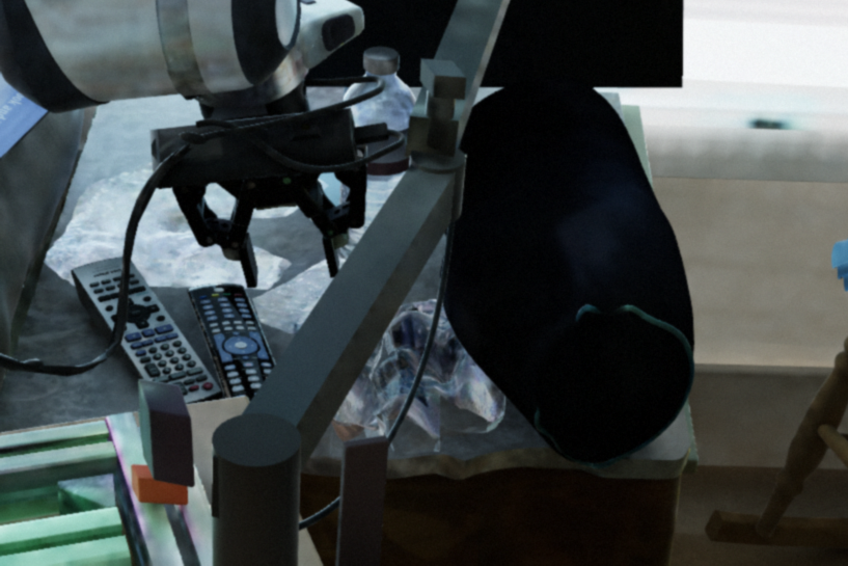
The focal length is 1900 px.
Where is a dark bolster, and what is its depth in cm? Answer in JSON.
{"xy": [566, 167], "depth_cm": 151.3}
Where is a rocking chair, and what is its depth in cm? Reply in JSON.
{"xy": [744, 527], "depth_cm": 218.8}
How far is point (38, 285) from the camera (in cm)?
160.0
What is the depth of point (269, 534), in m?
0.691
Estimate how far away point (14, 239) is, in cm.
152.3
